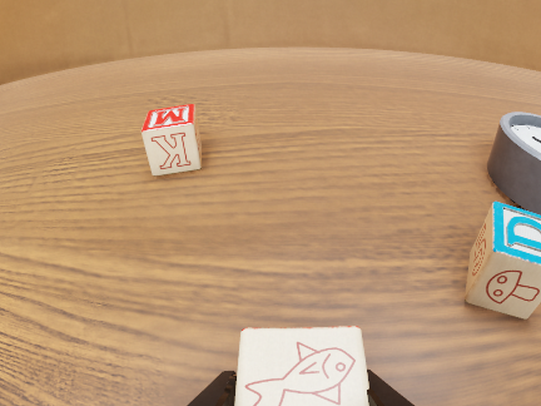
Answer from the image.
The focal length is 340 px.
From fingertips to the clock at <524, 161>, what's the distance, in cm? 15.3
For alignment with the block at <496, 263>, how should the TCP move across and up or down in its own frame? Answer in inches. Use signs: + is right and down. [+2.6, -1.1]
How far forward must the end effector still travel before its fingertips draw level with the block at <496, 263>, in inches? 0.8
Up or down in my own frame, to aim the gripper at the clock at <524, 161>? up
